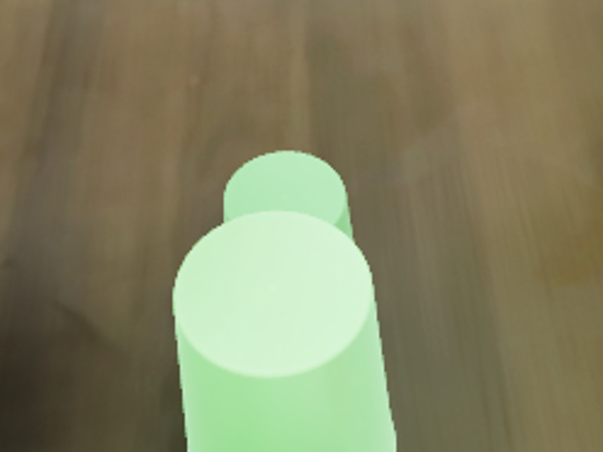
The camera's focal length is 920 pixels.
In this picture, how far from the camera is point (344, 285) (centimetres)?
about 19.6 cm
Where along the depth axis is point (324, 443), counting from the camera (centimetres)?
about 20.8 cm
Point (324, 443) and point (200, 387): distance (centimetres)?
about 3.2 cm
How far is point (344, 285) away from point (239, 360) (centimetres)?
about 2.8 cm
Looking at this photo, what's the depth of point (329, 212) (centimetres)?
about 31.5 cm
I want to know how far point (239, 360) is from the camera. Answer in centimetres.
about 18.6 cm
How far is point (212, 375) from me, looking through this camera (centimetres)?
about 19.0 cm
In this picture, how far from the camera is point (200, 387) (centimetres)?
about 19.9 cm
